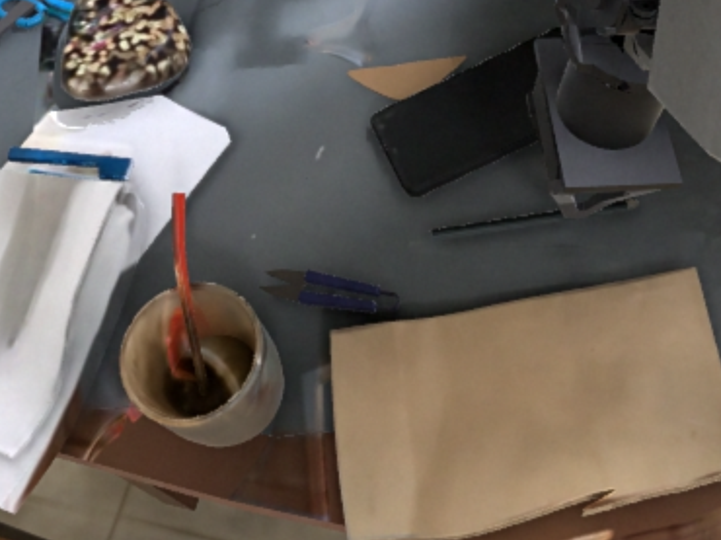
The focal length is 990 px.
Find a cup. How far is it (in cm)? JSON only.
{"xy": [154, 388], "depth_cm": 60.7}
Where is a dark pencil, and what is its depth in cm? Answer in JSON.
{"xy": [495, 225], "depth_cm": 67.7}
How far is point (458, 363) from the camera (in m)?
0.632
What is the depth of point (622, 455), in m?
0.563
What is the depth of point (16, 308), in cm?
69.1
